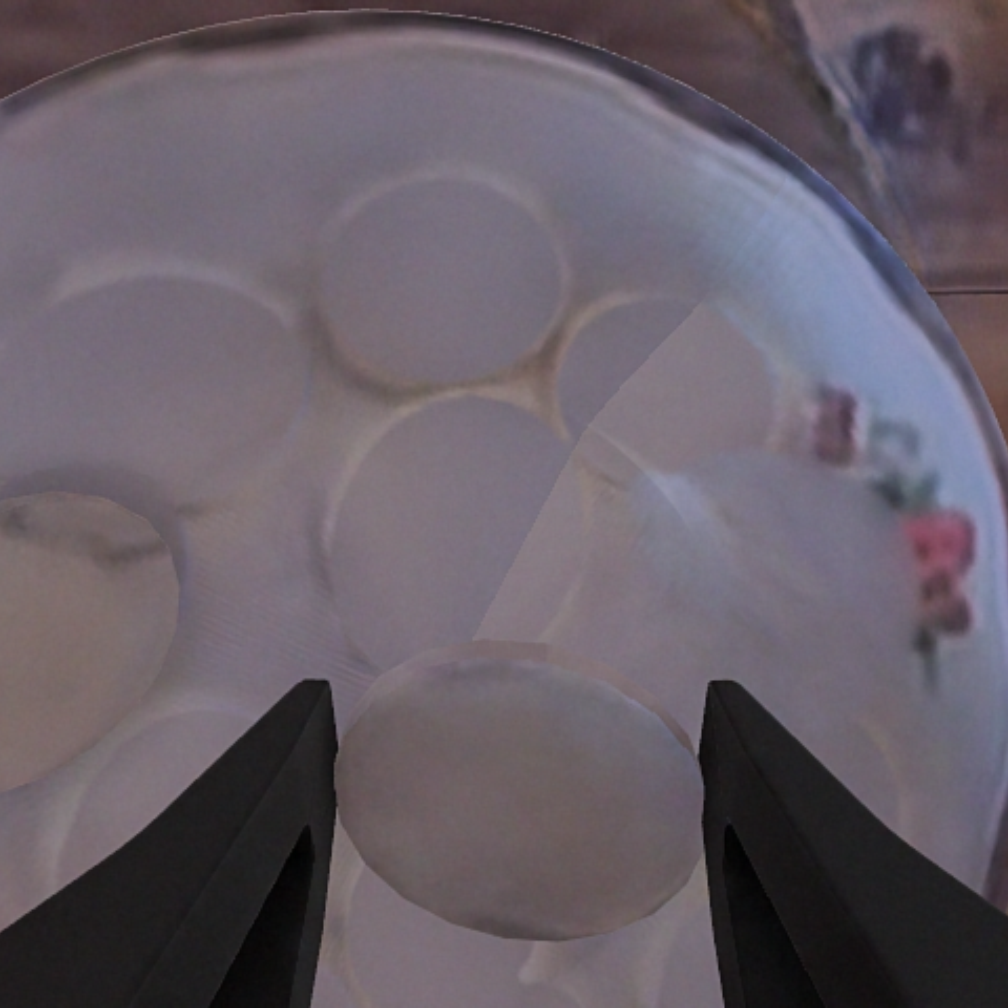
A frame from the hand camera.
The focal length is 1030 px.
### Width across the slice at <437, 799>, please.
Around 4.0cm across.

